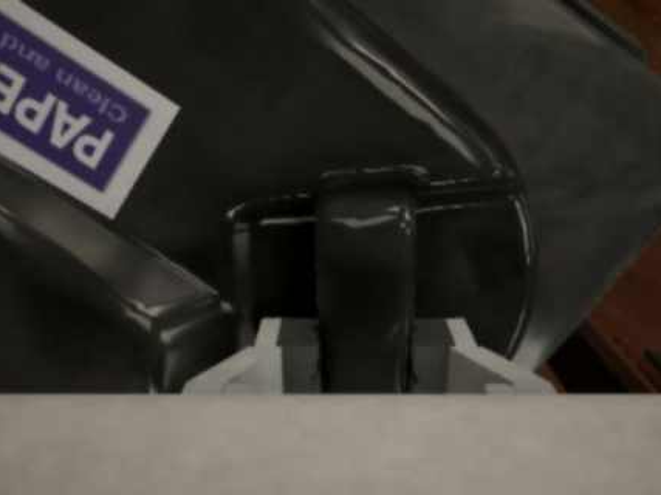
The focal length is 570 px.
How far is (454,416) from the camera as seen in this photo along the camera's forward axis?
0.09 m

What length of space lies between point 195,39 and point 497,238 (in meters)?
0.09

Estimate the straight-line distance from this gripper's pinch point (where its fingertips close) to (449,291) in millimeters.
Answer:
29

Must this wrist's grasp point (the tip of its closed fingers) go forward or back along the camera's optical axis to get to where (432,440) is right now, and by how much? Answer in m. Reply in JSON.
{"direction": "back", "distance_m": 0.066}

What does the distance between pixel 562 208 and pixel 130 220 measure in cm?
13.1

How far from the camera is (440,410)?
3.60 inches

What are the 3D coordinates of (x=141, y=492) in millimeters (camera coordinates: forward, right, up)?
(76, -25, -33)

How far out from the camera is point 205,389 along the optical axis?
0.11 meters

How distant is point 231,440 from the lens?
0.09 m

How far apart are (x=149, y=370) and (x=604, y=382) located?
755 mm

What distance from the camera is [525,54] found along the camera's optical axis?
16.8 cm

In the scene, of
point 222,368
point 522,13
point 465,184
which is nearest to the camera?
point 222,368

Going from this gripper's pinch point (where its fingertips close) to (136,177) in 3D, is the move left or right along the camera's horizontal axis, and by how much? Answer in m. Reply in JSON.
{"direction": "left", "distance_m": 0.055}

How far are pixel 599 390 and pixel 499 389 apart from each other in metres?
0.74

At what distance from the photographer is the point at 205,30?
129mm

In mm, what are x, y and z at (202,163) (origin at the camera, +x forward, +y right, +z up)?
(137, -31, 20)

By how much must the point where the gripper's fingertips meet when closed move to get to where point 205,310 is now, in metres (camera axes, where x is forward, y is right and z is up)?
(-0.007, -0.040, 0.009)

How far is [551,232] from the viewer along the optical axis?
0.608 ft

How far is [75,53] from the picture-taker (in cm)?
12.9

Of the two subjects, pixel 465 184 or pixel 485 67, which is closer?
pixel 465 184

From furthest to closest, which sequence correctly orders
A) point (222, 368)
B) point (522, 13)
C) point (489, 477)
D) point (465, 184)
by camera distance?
point (522, 13), point (465, 184), point (222, 368), point (489, 477)

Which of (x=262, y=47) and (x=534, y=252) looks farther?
(x=534, y=252)

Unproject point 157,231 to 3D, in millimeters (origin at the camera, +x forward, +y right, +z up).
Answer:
(141, -43, 4)

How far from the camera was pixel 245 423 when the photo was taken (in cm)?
8.9

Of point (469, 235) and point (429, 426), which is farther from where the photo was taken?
point (469, 235)

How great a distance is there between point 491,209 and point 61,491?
4.67 inches
